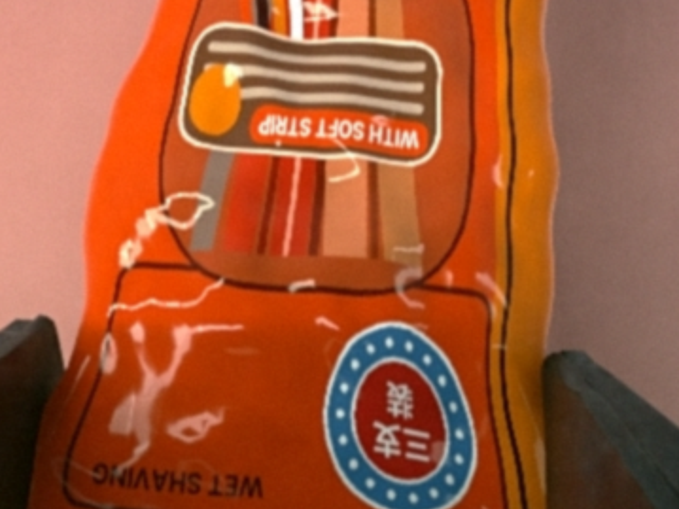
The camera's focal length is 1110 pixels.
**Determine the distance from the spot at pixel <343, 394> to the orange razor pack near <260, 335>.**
0.5 inches

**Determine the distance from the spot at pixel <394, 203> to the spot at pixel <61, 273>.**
3.8 inches

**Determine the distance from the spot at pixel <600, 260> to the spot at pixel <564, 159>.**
0.9 inches

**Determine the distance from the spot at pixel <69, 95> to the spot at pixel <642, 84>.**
4.6 inches

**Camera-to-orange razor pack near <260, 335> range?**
5.4 inches

